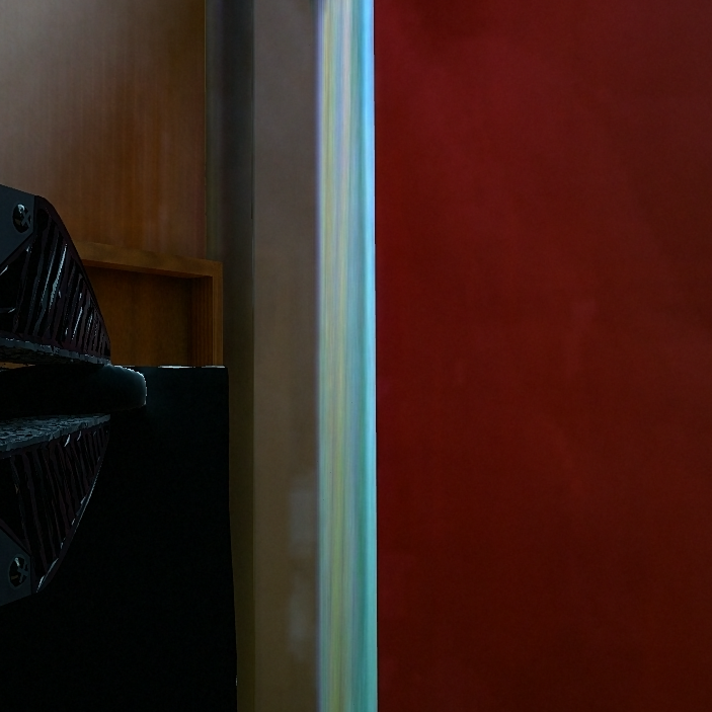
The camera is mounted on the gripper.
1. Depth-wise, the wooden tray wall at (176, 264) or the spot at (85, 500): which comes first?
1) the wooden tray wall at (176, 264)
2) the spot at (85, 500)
2
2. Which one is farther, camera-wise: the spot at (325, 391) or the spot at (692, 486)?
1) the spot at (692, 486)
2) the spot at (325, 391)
2
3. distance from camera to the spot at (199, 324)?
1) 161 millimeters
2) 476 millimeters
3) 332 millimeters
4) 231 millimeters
2
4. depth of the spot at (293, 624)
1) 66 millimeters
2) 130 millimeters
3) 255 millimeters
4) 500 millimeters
4
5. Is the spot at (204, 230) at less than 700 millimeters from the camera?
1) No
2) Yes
2
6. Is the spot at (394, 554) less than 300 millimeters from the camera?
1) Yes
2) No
2
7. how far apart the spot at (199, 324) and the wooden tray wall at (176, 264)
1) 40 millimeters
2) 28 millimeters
1
